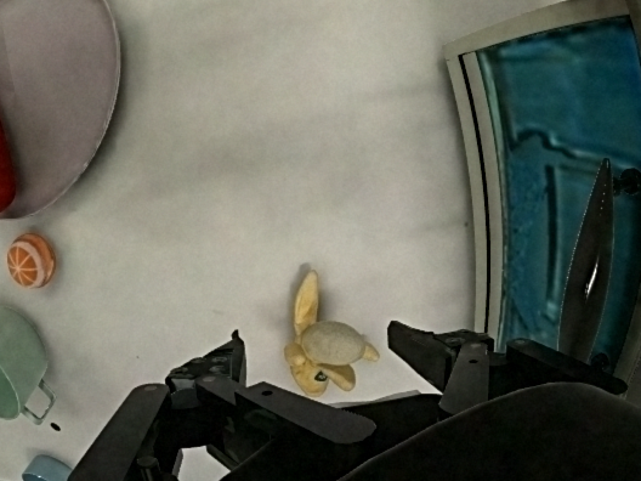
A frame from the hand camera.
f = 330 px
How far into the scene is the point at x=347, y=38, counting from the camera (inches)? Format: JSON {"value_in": 10.0}
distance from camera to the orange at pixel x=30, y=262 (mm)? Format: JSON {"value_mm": 222}
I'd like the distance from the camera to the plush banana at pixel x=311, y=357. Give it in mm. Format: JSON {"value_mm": 281}
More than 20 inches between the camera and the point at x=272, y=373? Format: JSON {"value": false}
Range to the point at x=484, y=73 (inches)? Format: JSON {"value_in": 8.5}
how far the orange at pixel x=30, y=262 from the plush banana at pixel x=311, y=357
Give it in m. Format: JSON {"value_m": 0.285}
